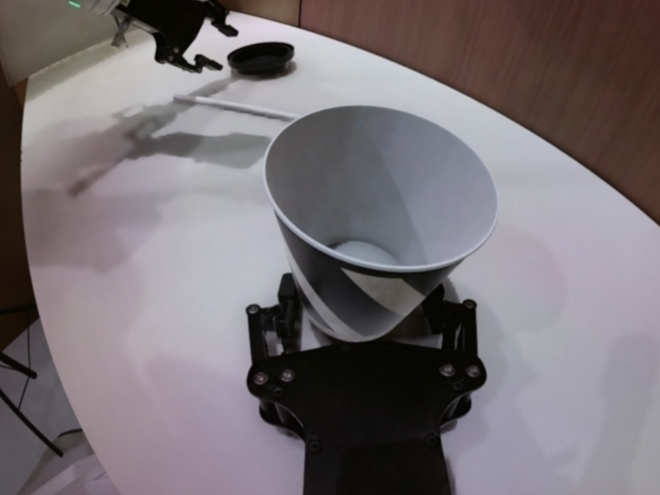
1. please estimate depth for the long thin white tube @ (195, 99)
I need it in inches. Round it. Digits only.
12
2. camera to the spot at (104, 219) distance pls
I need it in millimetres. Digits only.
206
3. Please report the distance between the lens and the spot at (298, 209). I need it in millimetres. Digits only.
155
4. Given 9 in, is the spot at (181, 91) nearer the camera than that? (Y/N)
N
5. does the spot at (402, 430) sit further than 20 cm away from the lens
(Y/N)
N
